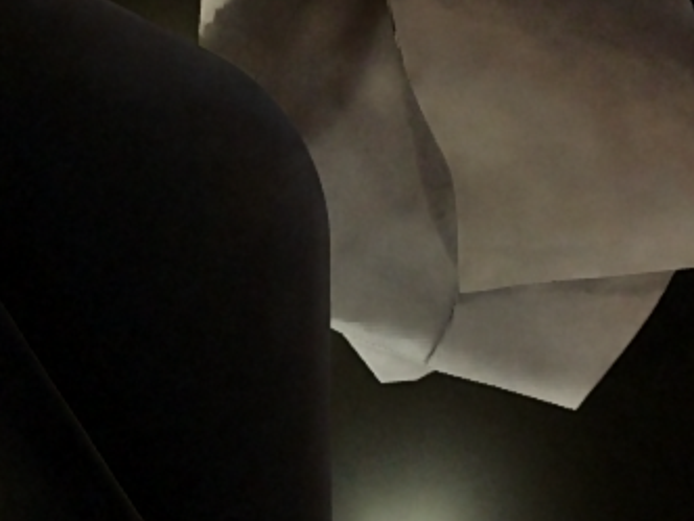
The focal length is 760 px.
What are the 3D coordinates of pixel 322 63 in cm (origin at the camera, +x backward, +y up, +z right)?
(-39.4, 10.4, -1.2)

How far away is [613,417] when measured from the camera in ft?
1.46

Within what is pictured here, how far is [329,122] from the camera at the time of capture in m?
0.40

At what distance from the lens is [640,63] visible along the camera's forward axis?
1.153 ft

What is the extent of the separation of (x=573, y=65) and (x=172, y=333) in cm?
33.3

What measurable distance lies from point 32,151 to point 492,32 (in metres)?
0.34

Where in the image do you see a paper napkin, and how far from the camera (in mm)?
(575, 183), 362 mm

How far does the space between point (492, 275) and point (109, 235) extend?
340 mm

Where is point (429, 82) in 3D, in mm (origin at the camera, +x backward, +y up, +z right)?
(-375, 89, 41)

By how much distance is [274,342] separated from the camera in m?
0.10

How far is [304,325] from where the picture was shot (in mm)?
134

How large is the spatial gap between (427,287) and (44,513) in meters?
0.39

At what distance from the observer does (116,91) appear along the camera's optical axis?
90mm

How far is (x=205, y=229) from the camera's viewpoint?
0.303ft

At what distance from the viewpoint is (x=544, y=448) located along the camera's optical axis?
45.9 centimetres
